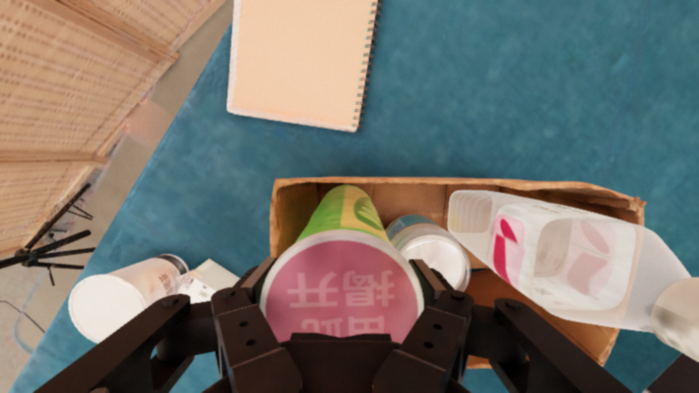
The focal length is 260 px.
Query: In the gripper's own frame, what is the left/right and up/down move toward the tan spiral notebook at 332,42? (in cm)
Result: 1.5 cm to the left, 18.8 cm up.
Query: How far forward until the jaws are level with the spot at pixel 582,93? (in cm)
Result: 17.1 cm.
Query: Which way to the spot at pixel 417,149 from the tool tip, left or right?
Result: Right.
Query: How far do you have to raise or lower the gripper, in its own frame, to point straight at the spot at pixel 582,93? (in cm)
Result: 13.7 cm up.
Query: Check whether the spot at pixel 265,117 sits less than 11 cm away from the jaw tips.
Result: No.
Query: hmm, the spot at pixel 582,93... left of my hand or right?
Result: Right.
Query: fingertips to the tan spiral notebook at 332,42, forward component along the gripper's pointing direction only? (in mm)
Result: 164 mm.
